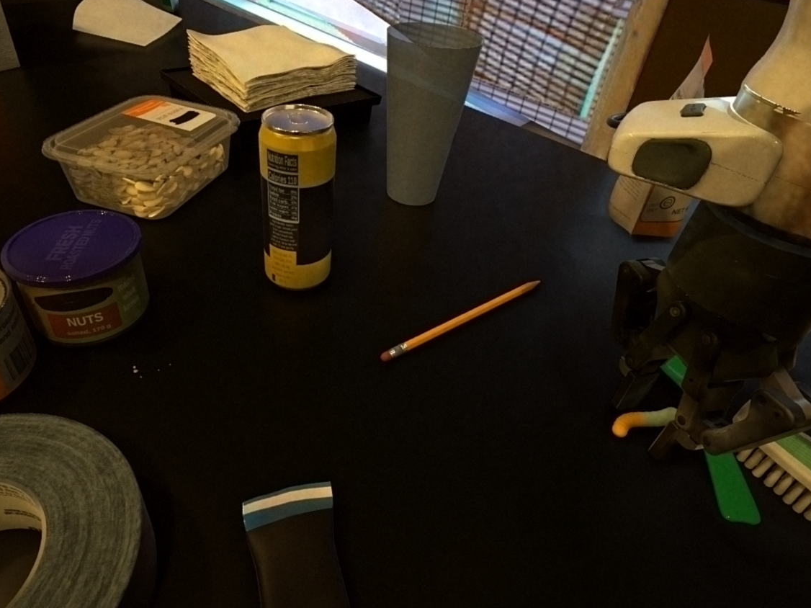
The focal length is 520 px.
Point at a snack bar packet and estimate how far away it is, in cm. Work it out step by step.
Location: (302, 560)
Endpoints: (254, 564), (335, 550)
Span in the image = √((335 − 254)² + (564 − 550)²) = 82 px
True span ≈ 4.1 cm
Depth = focal length × true span / span in the image = 520 × 4.1 / 82 = 26.0 cm
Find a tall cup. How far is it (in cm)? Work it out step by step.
Location: (426, 122)
Endpoints: (435, 23), (435, 196)
Span in the image = 196 − 23 = 173 px
True span ≈ 17.7 cm
Depth = focal length × true span / span in the image = 520 × 17.7 / 173 = 53.2 cm
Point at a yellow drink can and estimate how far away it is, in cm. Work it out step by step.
Location: (293, 209)
Endpoints: (297, 103), (297, 290)
Span in the image = 290 − 103 = 187 px
True span ≈ 15.0 cm
Depth = focal length × true span / span in the image = 520 × 15.0 / 187 = 41.7 cm
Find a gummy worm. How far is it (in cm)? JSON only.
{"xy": [655, 417], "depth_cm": 36.4}
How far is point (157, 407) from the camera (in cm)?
34.8
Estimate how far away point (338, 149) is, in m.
0.682
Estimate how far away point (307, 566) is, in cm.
26.4
